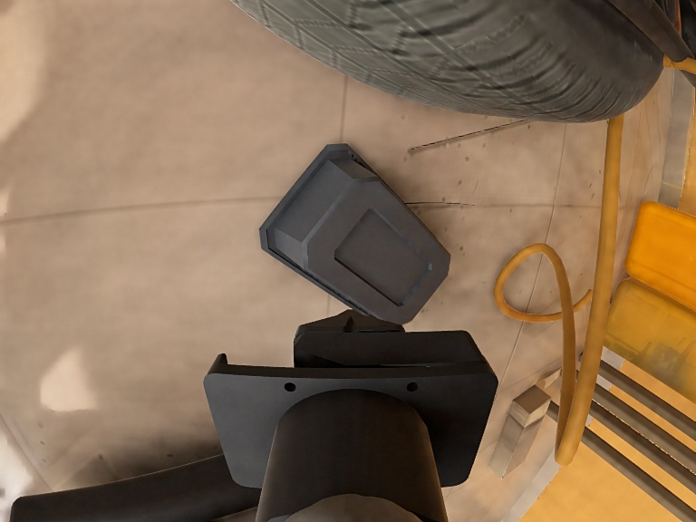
Q1. What's nearer the camera in this picture, the spot at pixel x=388, y=191 or the wooden rack seen at x=525, y=415?
(A) the spot at pixel x=388, y=191
(B) the wooden rack seen at x=525, y=415
A1. A

Q2. What is the depth value of the orange hose seen at x=566, y=450?
(A) 11.9 inches
(B) 7.6 inches
(C) 4.9 inches
(D) 18.6 inches
A2. B

Q3. Is the dark grey plastic tub seen at x=332, y=243 more distant from the camera than 5 inches?
(A) Yes
(B) No
A3. A

Q4. How much farther off is the spot at pixel x=336, y=46 than the spot at pixel x=239, y=459?
(A) 15.5 inches
(B) 2.8 inches
(C) 8.7 inches
(D) 4.9 inches
A4. B

Q5. depth check: the grey-brown slats seen at x=682, y=449 vs the spot at pixel x=464, y=455, which is farther
(A) the grey-brown slats seen at x=682, y=449
(B) the spot at pixel x=464, y=455
A5. A

